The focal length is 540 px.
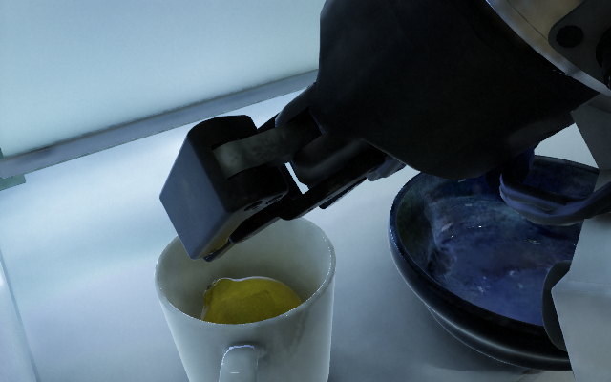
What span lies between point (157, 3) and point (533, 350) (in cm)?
40.6

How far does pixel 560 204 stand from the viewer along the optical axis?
11.9 centimetres

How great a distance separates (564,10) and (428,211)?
0.31 metres

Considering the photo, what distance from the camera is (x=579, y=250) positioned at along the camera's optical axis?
104 millimetres

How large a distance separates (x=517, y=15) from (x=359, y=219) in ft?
1.21

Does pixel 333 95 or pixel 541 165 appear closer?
pixel 333 95

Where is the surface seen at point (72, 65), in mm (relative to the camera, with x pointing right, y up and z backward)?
(-200, 107, -464)

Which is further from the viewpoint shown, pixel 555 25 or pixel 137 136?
pixel 137 136

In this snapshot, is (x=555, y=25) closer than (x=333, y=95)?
Yes

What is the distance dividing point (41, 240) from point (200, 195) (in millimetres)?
363

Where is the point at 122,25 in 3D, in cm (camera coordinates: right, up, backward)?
(-16.0, 14.5, -47.3)

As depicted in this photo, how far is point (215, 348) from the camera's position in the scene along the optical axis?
24.7cm

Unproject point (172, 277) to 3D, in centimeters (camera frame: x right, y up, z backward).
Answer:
(-7.1, -4.6, -29.0)

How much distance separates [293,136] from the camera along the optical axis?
6.41 inches

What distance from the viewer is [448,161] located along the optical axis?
14.8cm

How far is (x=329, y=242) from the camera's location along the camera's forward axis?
0.28m

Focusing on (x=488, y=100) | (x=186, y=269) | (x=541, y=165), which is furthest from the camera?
(x=541, y=165)

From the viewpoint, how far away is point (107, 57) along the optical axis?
478 mm

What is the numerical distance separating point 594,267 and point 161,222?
418mm

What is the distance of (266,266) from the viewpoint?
330 millimetres

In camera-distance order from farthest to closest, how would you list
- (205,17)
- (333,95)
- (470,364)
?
(205,17), (470,364), (333,95)

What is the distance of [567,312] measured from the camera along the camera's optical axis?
0.10 m

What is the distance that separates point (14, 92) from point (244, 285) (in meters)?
0.29
